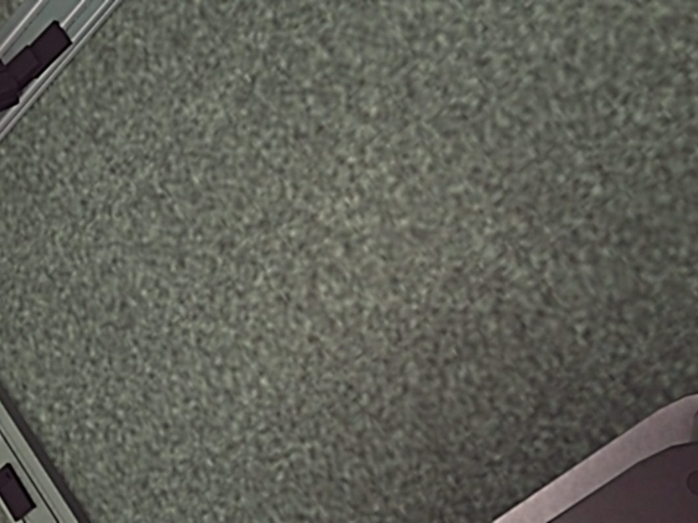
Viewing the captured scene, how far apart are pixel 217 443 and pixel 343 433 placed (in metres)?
0.148

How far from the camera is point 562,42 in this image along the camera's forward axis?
0.902m

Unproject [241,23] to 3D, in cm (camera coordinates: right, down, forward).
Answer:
(-11.1, -24.6, 102.1)

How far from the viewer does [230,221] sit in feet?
3.412

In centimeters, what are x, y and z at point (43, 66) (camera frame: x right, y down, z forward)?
(-33.4, -21.4, 108.1)

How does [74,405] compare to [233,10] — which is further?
[74,405]

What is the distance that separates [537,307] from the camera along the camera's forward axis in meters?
0.925

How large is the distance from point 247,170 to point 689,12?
455 mm

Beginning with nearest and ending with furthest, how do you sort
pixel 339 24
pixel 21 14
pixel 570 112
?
pixel 570 112
pixel 339 24
pixel 21 14

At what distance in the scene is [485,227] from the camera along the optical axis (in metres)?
0.939

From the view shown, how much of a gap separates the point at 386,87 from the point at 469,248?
17.8 cm

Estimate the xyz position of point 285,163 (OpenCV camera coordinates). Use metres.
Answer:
(-0.065, -0.101, 1.012)

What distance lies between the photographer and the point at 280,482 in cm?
103.6

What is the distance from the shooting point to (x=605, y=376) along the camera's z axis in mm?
906

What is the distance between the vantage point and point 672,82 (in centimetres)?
86.9

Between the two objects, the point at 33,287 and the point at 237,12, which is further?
the point at 33,287

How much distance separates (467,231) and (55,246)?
1.581 ft

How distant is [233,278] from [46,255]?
24.3cm

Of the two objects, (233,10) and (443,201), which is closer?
(443,201)

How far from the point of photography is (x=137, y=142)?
1.076m

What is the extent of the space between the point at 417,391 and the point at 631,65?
1.212 feet

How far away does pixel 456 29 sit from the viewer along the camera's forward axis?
93.8 centimetres

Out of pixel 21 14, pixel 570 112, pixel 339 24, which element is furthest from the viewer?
pixel 21 14
